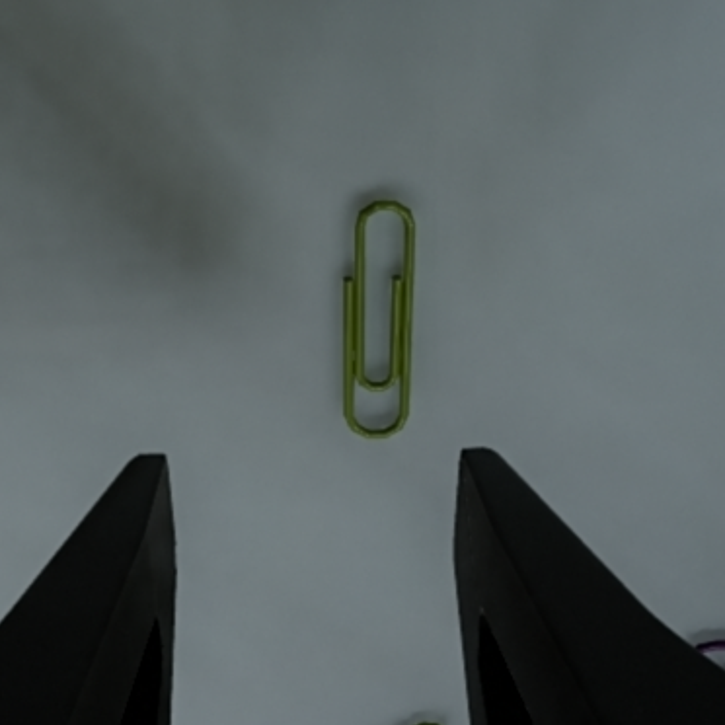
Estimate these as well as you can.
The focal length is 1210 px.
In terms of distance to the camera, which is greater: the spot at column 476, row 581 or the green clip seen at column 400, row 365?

The green clip seen at column 400, row 365

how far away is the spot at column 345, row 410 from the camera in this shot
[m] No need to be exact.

About 0.14 m

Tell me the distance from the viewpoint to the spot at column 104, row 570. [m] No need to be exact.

About 0.09 m

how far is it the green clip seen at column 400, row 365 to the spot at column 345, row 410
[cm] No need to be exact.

About 1 cm

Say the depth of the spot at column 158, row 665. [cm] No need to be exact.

About 10 cm

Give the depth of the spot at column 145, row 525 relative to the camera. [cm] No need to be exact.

About 9 cm

